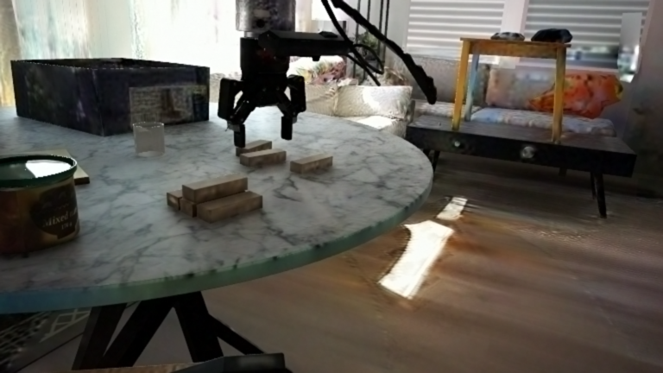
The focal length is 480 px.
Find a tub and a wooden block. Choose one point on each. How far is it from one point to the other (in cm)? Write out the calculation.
Tub: pixel (34, 218), depth ~ 42.5 cm
Wooden block: pixel (251, 160), depth ~ 73.3 cm
Offset in the image plane ~ 15.8 cm
Depth offset = 73.3 - 42.5 = 30.8 cm
Straight-line distance = sqrt(offset in the image plane**2 + depth offset**2) = sqrt(15.8**2 + 30.8**2) = 34.6 cm
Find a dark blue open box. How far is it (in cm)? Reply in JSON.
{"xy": [108, 97], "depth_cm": 86.7}
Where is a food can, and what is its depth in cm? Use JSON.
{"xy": [13, 177], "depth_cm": 42.3}
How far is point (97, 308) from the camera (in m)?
0.913
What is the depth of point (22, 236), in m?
0.424
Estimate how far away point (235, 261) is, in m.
0.437
